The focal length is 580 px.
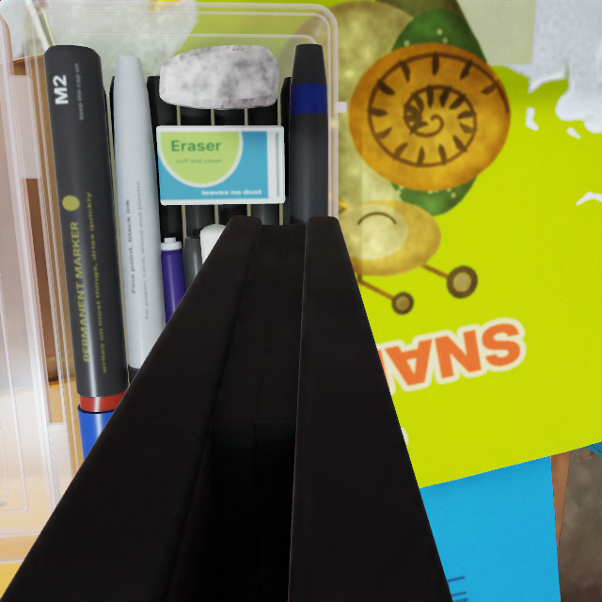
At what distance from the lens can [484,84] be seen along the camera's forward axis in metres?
0.19

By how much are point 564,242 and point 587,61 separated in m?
0.06

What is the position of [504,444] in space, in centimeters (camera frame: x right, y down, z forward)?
(7.6, 5.4, 21.7)

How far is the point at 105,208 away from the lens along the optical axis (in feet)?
0.53

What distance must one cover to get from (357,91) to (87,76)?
0.08 metres

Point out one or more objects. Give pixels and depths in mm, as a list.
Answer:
- smudged whitish eraser (241,86): 163 mm
- permanent marker (106,364): 168 mm

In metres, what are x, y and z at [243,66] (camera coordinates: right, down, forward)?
(-0.016, -0.066, 0.162)

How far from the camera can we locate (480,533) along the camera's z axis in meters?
0.23

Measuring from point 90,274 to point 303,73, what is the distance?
8.2cm

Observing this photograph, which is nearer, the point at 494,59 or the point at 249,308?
the point at 249,308

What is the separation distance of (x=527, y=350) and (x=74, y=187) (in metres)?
0.16

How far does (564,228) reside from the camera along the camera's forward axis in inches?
7.99

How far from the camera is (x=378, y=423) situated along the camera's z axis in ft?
0.12

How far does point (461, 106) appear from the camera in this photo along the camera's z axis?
190 millimetres

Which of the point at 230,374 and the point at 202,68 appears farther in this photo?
the point at 202,68

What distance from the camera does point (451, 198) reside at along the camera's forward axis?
196 millimetres

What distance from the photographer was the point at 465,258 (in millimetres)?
201

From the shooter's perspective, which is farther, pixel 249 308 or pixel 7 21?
pixel 7 21
